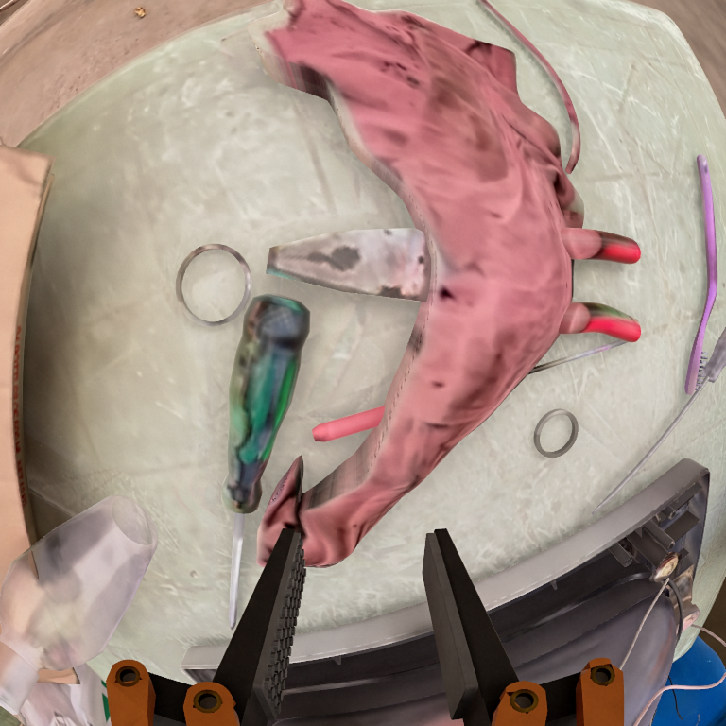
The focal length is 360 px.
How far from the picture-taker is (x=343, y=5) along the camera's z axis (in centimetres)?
12.5

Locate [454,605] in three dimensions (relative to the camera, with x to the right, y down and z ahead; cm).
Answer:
(2.4, 6.5, 7.8)

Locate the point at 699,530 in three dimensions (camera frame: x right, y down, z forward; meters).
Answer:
(0.272, 0.136, 0.176)

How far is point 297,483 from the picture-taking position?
175 mm

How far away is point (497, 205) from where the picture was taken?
0.144 meters

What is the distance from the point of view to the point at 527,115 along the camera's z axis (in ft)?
0.516

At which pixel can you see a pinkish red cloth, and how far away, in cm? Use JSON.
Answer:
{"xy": [449, 123], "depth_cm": 14.2}

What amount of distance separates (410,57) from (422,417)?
0.178 metres

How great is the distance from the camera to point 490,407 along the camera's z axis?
162mm

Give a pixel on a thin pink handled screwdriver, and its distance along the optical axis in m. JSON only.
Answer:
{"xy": [371, 416], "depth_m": 0.179}

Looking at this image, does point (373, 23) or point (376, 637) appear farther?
point (376, 637)

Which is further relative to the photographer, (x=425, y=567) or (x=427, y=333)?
(x=427, y=333)

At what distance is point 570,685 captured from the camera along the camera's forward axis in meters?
0.045

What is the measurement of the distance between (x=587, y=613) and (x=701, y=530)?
13.6cm

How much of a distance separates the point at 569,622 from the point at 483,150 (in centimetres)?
27.0

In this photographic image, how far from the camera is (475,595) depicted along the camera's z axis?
8.1 centimetres

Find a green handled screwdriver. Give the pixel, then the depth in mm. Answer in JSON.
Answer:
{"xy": [264, 400], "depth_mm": 157}

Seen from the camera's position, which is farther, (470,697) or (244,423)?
(244,423)

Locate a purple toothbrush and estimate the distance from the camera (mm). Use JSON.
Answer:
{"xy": [695, 362], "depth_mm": 174}

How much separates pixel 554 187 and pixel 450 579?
19.5 cm

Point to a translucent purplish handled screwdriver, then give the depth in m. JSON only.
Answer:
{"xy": [717, 355], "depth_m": 0.171}

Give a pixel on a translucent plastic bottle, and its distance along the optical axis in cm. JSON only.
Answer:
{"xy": [84, 565], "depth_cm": 12.4}

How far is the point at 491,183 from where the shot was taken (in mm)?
144
